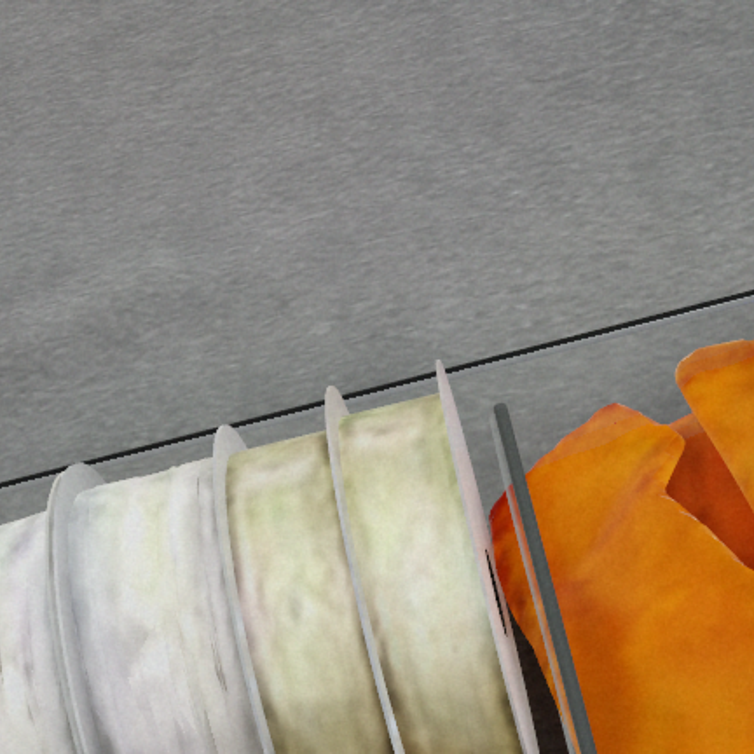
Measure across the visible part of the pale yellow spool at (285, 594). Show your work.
Real span: about 2.1 cm
Edge pixels: (230, 607), (361, 578)
Span in the image = sqrt((361 - 230)^2 + (607 - 578)^2) = 134 px
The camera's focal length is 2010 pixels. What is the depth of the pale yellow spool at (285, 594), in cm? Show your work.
Depth = focal length * real span / span in the image = 2010 * 2.1 / 134 = 31.5 cm
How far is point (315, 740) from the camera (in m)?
0.32
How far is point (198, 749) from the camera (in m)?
0.32
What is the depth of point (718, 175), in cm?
47.2
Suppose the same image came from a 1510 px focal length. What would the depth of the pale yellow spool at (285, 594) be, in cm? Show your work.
Depth = focal length * real span / span in the image = 1510 * 2.1 / 134 = 23.7 cm
